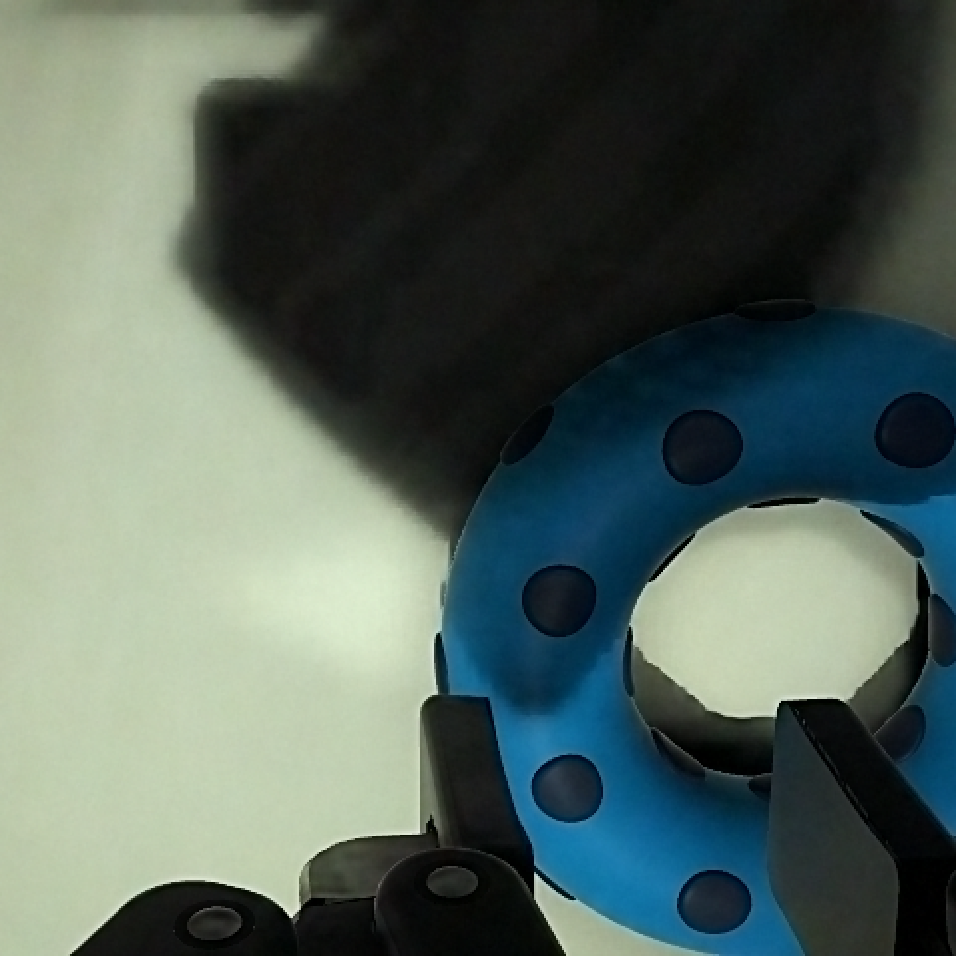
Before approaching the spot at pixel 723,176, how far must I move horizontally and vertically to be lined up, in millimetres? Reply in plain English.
The offset is 23 millimeters to the right and 56 millimeters up.
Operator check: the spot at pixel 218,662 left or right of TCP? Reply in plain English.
The answer is left.
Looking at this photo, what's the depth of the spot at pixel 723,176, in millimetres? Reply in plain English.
I'd estimate 226 millimeters.
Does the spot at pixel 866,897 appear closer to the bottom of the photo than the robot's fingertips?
Yes.
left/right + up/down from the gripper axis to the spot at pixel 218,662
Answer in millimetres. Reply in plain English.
The alignment correction needed for the spot at pixel 218,662 in the tool frame is 49 millimeters to the left and 18 millimeters down.
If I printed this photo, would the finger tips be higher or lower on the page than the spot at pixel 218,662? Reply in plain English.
In the photo, the finger tips appear lower than the spot at pixel 218,662.
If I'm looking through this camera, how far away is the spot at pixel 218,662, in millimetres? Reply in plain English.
About 248 millimeters.
